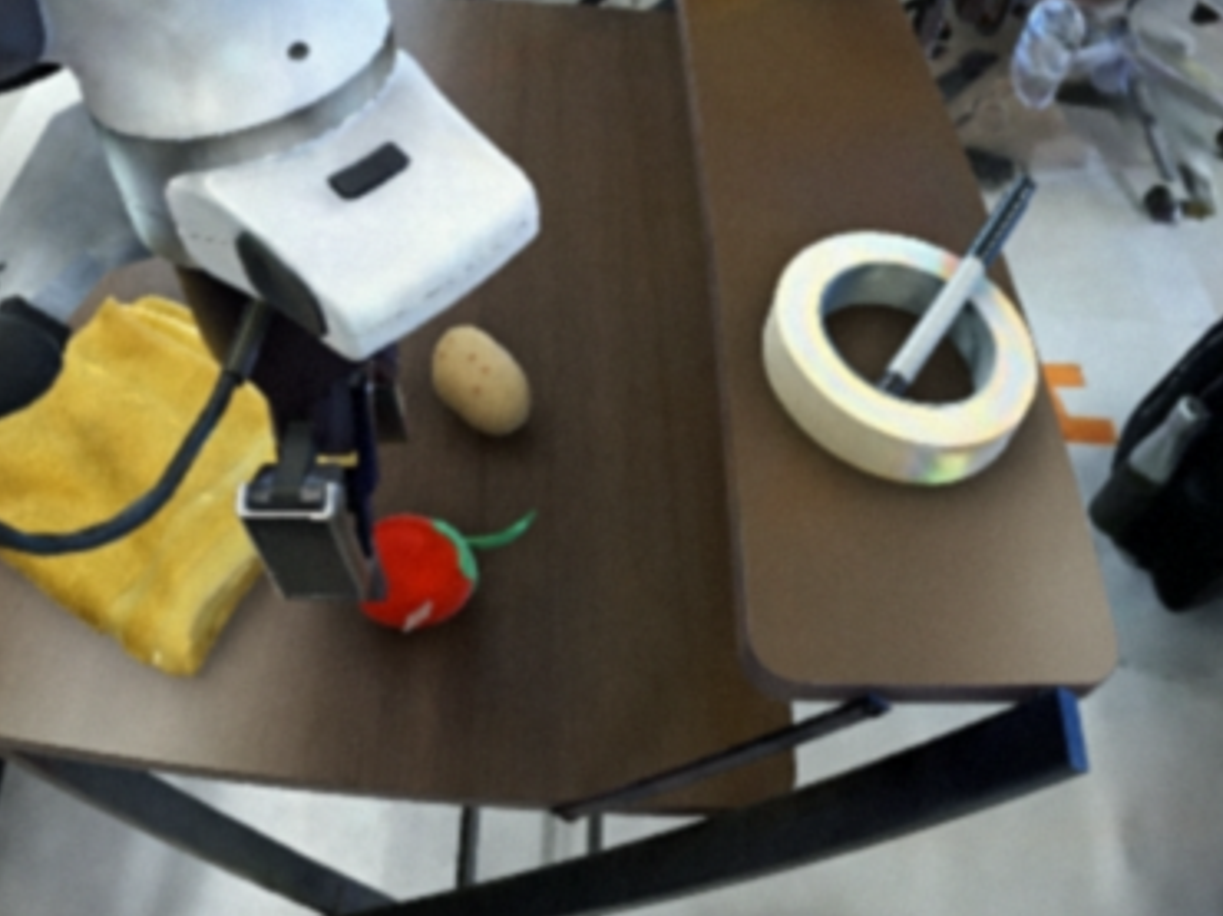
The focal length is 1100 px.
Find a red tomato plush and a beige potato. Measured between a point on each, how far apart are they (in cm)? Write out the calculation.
Red tomato plush: at (431, 560), depth ≈ 46.6 cm
Beige potato: at (487, 381), depth ≈ 54.8 cm
Offset across the image ≈ 8.1 cm
Depth offset = 54.8 − 46.6 = 8.2 cm
Distance = √(offset across the image² + depth offset²) = √(8.1² + 8.2²) = 11.5 cm
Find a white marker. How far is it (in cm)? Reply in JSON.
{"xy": [943, 305], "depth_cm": 41.4}
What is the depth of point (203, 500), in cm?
51.1
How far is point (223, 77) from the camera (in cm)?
25.0
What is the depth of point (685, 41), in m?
0.587
